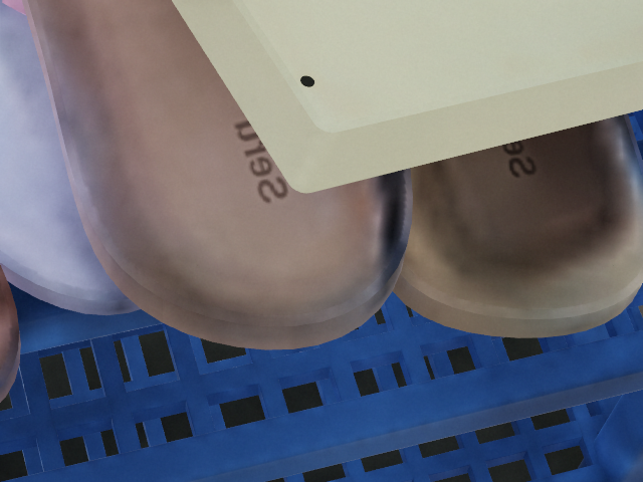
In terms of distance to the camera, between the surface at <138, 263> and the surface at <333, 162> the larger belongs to the surface at <138, 263>.
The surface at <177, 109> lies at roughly 44.0 centimetres from the camera.
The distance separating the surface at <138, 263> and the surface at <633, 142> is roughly 14.3 centimetres.
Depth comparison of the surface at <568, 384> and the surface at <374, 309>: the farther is the surface at <568, 384>.
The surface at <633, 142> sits 48.0 centimetres from the camera.
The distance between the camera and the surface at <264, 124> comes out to 37.3 centimetres.
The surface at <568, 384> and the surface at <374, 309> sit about 19.8 centimetres from each other.
